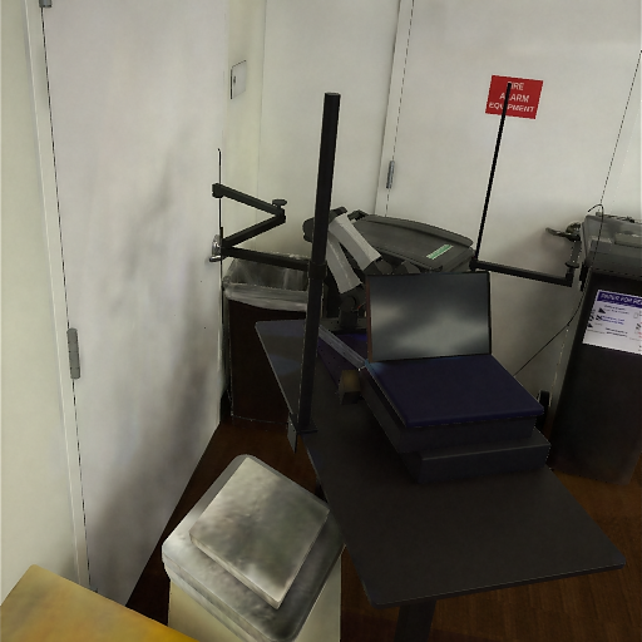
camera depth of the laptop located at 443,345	2.0 metres
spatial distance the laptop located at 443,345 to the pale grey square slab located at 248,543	0.8 metres
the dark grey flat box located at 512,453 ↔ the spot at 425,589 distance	0.5 metres
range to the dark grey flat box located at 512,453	1.8 metres
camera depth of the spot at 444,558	1.6 metres
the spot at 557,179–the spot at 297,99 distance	1.2 metres
